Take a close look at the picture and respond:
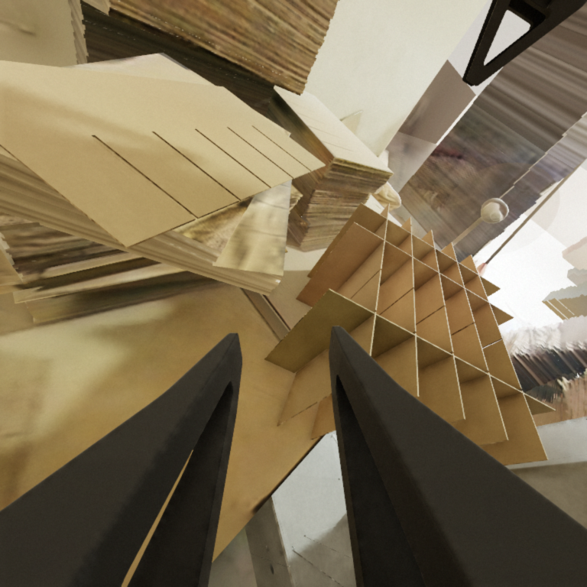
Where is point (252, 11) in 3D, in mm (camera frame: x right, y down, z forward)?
(-67, -461, 416)

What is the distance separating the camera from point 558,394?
98.0 centimetres

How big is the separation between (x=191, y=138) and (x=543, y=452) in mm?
466

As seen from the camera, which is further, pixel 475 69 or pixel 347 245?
pixel 347 245

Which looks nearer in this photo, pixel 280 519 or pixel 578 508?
pixel 578 508

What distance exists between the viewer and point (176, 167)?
21.2 cm

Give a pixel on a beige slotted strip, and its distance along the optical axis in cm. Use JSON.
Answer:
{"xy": [37, 135], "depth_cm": 16.6}

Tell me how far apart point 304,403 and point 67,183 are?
288 mm

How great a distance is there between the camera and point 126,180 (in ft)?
0.582

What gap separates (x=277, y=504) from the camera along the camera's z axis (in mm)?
435

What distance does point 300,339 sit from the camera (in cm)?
33.4

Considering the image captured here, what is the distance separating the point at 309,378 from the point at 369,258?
8.06 inches

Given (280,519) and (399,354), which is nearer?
(399,354)

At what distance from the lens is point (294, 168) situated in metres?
0.320

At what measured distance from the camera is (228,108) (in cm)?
34.3

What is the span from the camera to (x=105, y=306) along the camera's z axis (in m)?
0.341

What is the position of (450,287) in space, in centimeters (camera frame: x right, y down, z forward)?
(25.6, -1.1, 41.3)

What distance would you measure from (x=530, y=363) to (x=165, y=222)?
1.656 m
